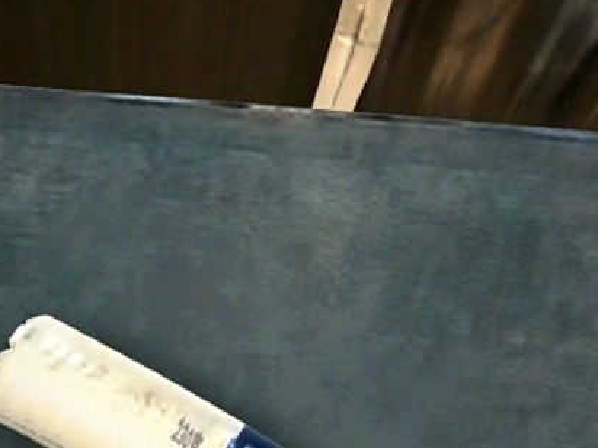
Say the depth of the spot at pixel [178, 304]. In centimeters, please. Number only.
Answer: 67.9
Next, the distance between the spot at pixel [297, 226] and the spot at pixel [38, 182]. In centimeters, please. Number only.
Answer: 12.2
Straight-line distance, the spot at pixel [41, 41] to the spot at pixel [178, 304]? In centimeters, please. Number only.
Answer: 40.6
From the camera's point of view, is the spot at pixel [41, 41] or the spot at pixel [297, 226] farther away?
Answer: spot at pixel [41, 41]
